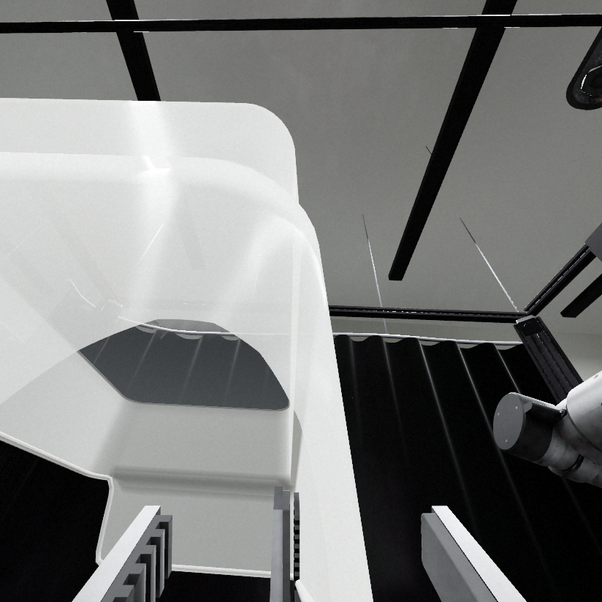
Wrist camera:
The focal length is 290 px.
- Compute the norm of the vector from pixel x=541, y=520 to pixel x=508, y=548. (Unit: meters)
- Around 0.210 meters
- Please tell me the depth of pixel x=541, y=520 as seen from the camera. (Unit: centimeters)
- Around 124.3 centimeters
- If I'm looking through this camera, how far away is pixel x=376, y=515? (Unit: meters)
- Around 1.210 meters
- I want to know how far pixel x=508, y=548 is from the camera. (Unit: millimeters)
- Around 1157 millimeters
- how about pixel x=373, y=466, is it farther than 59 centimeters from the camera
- Yes
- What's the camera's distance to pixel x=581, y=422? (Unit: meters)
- Around 0.314 meters
